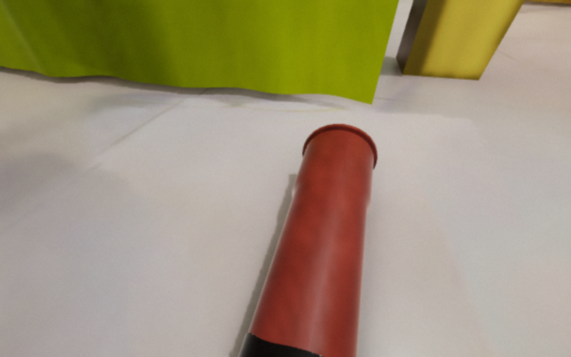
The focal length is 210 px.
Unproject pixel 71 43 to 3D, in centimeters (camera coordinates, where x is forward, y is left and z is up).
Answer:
(27.6, 27.5, 17.4)

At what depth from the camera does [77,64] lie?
0.947 ft

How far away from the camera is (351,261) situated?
75 mm

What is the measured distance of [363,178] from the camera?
102 millimetres

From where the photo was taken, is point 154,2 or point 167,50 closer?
point 154,2

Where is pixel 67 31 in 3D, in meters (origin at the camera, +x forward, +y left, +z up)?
(0.269, 0.274, 0.184)

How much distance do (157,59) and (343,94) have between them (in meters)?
0.219

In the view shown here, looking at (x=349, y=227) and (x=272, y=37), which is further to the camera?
(x=272, y=37)

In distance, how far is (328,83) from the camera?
0.778ft

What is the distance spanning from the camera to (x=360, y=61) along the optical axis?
0.210 m

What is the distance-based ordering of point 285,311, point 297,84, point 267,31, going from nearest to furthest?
point 285,311
point 267,31
point 297,84

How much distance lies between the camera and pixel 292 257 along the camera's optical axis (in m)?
0.075

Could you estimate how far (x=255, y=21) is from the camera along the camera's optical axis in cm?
21.4

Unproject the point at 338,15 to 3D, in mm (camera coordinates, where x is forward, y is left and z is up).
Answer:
(202, -50, 153)

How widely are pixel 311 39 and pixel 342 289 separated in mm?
230

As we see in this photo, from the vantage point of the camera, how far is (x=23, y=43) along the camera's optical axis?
0.286 meters

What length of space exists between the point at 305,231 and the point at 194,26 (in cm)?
25.4

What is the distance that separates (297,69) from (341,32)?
5.3cm

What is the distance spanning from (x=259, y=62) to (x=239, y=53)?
0.99 inches

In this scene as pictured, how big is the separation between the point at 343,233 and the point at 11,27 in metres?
0.487

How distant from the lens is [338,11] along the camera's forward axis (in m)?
0.200

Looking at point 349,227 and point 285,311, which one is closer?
point 285,311

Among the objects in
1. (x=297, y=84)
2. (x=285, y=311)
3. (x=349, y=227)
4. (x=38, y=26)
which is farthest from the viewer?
(x=38, y=26)
